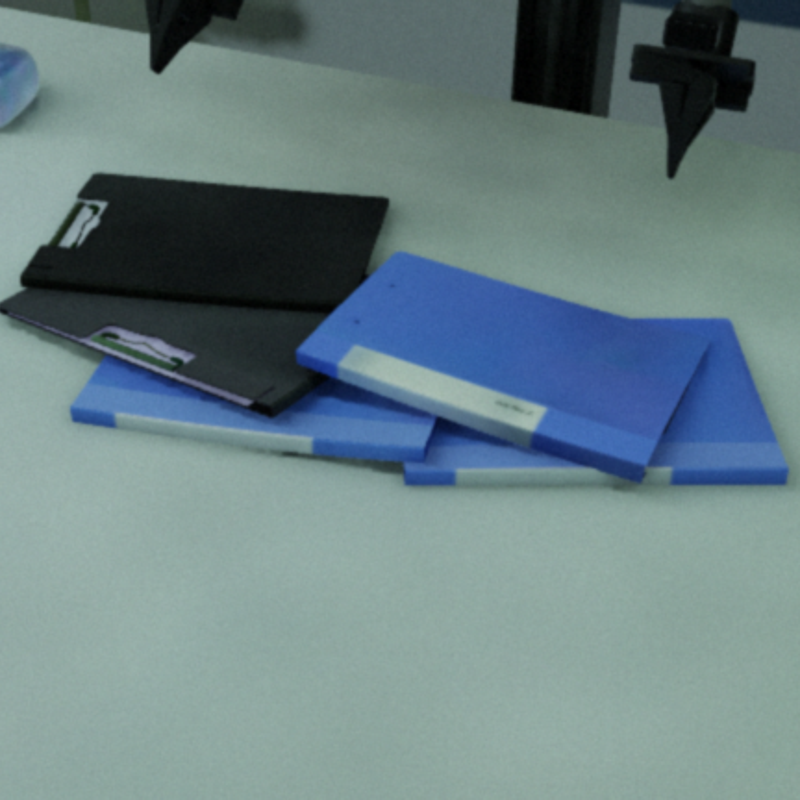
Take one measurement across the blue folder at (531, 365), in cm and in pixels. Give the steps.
Actual size ~ 30.6 cm
Edges: (341, 304), (675, 411)
Size in pixels = sqrt((675 - 341)**2 + (411 - 304)**2) = 351 px
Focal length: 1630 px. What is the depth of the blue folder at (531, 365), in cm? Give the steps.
Distance from the camera = focal length * actual size / size in pixels = 1630 * 30.6 / 351 = 142.1 cm
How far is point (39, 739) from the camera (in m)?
1.126
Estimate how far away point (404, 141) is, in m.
1.786
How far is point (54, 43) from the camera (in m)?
1.994
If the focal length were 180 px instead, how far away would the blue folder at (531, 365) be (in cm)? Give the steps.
Distance from the camera = focal length * actual size / size in pixels = 180 * 30.6 / 351 = 15.7 cm
